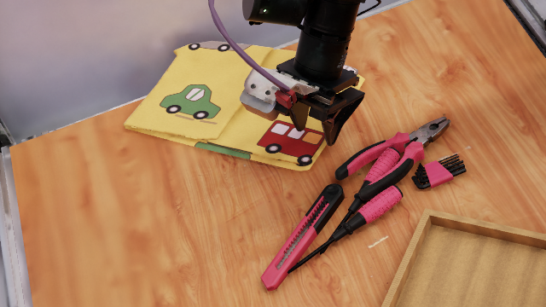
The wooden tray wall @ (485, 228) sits 1.17 m from the camera.
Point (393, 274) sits 1.18 m from the camera.
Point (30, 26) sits 1.42 m from the camera.
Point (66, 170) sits 1.41 m from the camera.
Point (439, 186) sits 1.25 m from the camera.
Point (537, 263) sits 1.14 m from the camera.
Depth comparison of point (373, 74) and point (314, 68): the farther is point (373, 74).
